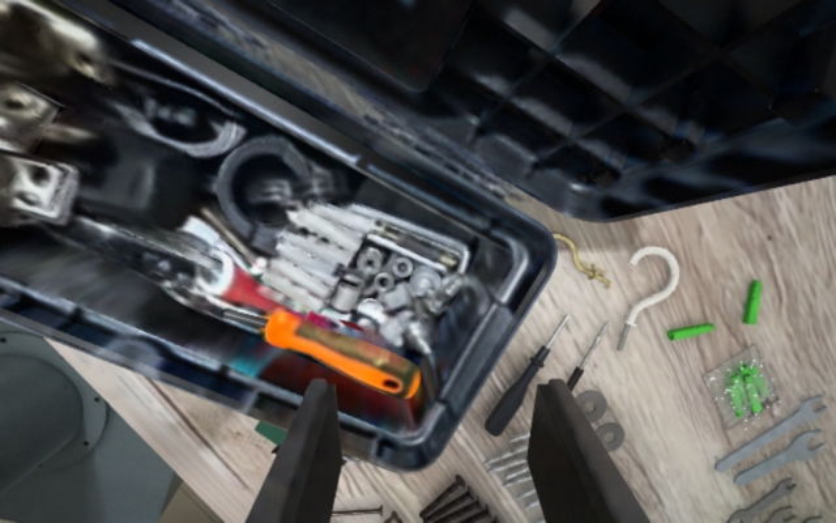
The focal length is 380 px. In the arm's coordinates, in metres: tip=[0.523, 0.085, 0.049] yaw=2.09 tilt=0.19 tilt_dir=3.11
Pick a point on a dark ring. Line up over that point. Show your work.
Dark ring: pixel (229, 233)
Going straight down, the gripper lands at: (413, 321)
Offset right in the picture: about -0.083 m
Offset up in the picture: about 0.042 m
Picture right, in the arm's axes = (cos(yaw), sin(yaw)) = (cos(2.09), sin(2.09)) = (-0.496, 0.868)
Picture up, in the arm's axes = (-sin(yaw), cos(yaw)) = (-0.868, -0.496)
Move = offset right * picture right + offset up * picture up = -0.083 * (-0.496, 0.868) + 0.042 * (-0.868, -0.496) = (0.005, -0.093) m
Goal = tip + move = (0.523, 0.085) + (0.005, -0.093) = (0.528, -0.008) m
Length of the move = sqrt(0.005^2 + (-0.093)^2) = 0.093 m
Lined up before the move (within 0.02 m)? 0.093 >= 0.02, so no
